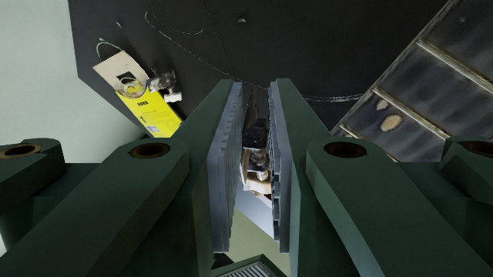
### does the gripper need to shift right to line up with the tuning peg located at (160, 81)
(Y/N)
N.

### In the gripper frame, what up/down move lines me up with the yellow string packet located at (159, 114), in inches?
Down 4.2 in.

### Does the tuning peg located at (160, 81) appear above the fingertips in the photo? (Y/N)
Y.

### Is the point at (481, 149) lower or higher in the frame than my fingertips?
Lower.

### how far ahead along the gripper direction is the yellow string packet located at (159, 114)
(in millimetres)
~334 mm.

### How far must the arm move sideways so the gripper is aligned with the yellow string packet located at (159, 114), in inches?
Left 5.5 in.

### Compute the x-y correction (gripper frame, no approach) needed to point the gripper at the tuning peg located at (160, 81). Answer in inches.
Left 4.6 in, down 1.8 in.

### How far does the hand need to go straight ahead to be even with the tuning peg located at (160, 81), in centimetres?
~27.0 cm.

